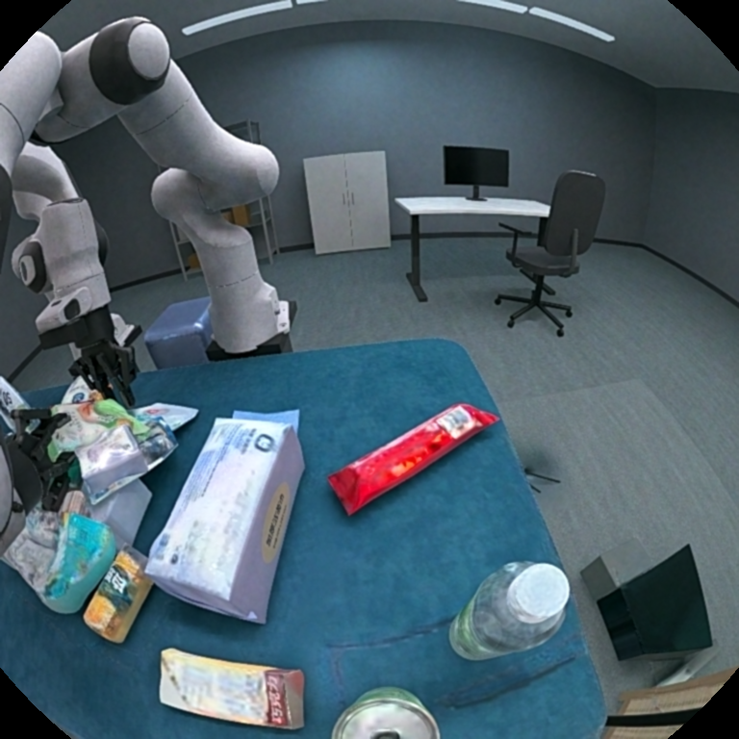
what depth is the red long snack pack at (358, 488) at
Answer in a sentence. The camera is separated from the red long snack pack at (358, 488) by 33.9 centimeters.
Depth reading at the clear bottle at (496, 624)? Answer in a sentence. Measured from the camera, the clear bottle at (496, 624) is 12.9 centimeters away.
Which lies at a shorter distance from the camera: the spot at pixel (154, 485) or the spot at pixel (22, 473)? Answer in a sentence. Between the spot at pixel (154, 485) and the spot at pixel (22, 473), the one more in the foreground is the spot at pixel (22, 473).
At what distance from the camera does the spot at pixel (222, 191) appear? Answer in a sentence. The camera depth at the spot at pixel (222, 191) is 44.9 centimeters.
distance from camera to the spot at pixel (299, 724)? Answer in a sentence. The camera is separated from the spot at pixel (299, 724) by 15.6 centimeters.
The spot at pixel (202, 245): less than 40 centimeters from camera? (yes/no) no
